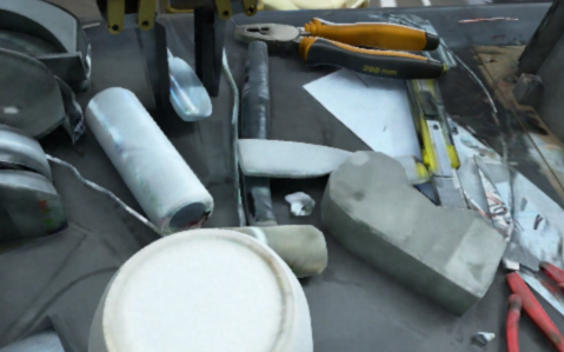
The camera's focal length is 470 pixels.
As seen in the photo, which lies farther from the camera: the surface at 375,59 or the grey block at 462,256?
the surface at 375,59

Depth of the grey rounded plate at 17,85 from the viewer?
~32.0 cm

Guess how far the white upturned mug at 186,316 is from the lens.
~16.2 cm

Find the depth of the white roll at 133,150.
~30.2 cm

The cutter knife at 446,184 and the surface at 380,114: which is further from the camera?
the surface at 380,114

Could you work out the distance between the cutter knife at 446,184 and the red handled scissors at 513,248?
~6.6 cm

